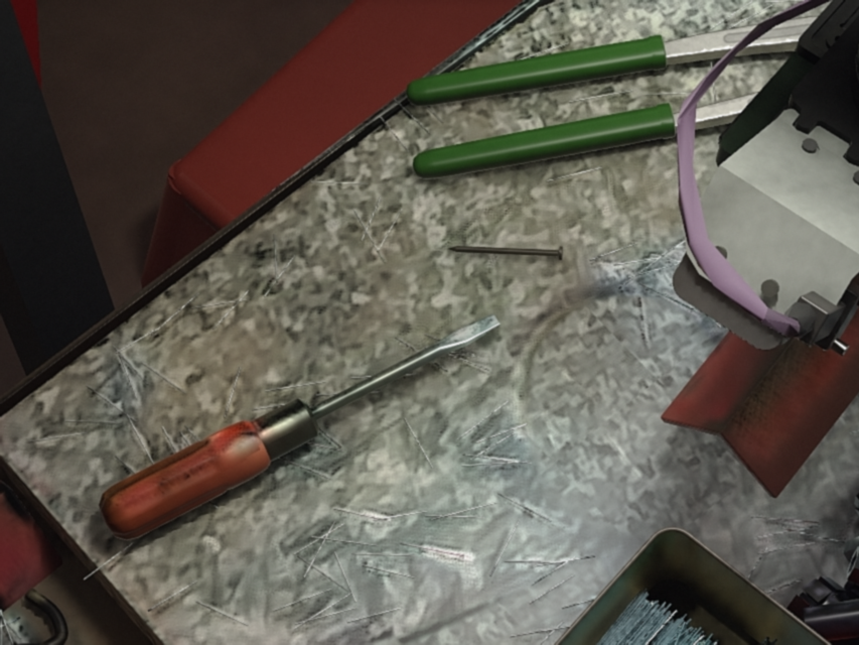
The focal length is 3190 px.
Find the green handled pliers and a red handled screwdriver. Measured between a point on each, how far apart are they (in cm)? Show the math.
Green handled pliers: pixel (542, 71), depth ≈ 121.1 cm
Red handled screwdriver: pixel (245, 452), depth ≈ 113.8 cm
Offset in the image plane ≈ 17.7 cm
Depth offset = 121.1 - 113.8 = 7.3 cm
Distance = sqrt(offset in the image plane^2 + depth offset^2) = sqrt(17.7^2 + 7.3^2) = 19.1 cm
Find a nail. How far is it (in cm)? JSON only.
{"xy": [470, 249], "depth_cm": 118.8}
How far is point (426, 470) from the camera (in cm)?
115.5
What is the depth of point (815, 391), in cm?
112.3
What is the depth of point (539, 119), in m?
1.214
